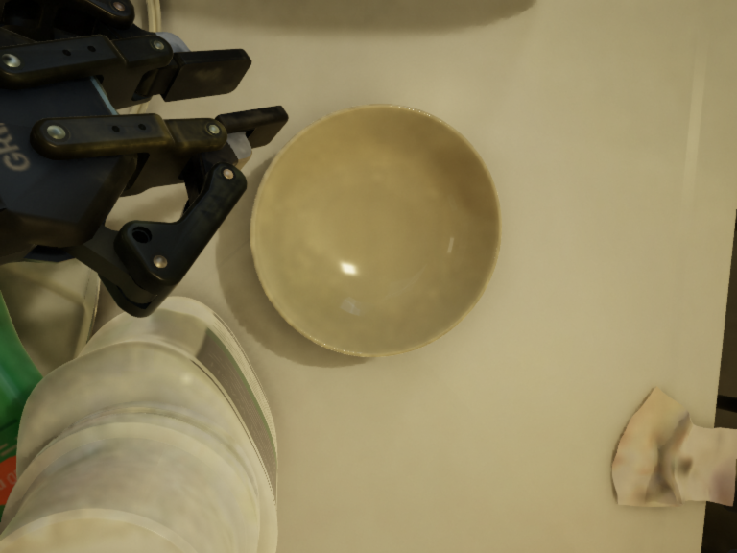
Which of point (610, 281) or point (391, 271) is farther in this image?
point (610, 281)

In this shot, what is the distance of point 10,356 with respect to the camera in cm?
27.6

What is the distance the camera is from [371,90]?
0.359 meters

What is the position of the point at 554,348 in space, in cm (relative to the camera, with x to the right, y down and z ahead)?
(12.9, 5.0, 39.7)

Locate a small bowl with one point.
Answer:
(357, 205)

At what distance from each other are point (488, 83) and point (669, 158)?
143mm

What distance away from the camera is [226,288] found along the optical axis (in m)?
0.353

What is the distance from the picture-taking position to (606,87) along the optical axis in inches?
15.29

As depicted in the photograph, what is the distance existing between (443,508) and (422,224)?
195mm

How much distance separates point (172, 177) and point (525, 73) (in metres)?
0.259

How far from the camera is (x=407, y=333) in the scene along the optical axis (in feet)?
1.106

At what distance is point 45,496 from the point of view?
0.140 m

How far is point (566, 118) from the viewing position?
385 mm

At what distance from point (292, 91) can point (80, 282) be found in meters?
0.168

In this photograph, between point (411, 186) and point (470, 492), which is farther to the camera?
point (470, 492)

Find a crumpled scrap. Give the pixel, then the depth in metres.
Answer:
(656, 443), 0.413 metres

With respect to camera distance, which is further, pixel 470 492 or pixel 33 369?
pixel 470 492

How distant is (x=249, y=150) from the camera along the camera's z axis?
225 mm

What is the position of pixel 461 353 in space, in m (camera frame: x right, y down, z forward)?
(0.062, 0.052, 0.385)
